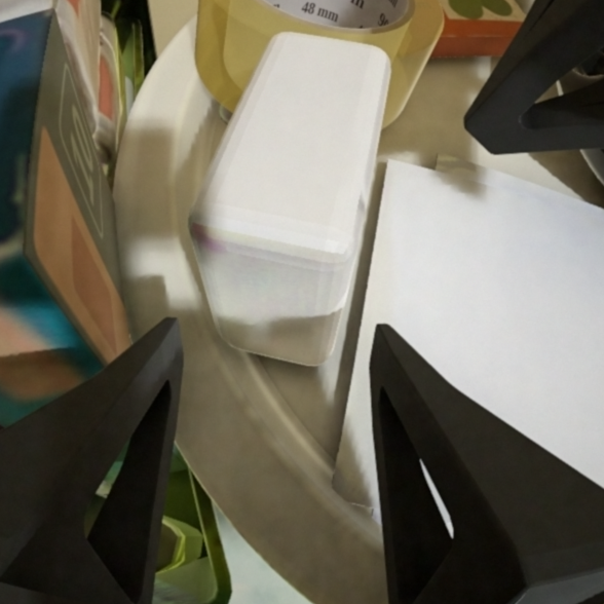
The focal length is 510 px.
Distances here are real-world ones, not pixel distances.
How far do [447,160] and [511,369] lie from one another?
96mm

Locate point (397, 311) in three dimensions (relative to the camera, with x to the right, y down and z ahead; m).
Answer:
(0.032, 0.003, 0.170)

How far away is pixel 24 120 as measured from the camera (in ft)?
0.274

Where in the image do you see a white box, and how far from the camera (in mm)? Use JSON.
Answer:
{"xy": [284, 170], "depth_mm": 111}

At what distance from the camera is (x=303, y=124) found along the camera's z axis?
118mm

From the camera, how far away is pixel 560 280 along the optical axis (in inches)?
7.05

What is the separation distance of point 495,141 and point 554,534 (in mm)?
107

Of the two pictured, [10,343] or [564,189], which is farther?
[564,189]

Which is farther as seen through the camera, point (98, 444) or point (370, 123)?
point (370, 123)

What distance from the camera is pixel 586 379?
161mm

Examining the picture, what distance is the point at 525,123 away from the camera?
0.387ft

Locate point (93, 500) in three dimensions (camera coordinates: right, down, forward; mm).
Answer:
(-70, 69, 155)

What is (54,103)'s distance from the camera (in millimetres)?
101

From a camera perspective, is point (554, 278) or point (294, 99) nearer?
point (294, 99)

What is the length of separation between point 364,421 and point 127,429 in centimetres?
8.8

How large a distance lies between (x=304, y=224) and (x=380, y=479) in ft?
0.189

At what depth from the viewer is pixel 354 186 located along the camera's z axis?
0.364 ft

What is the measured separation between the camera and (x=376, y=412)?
0.111 meters
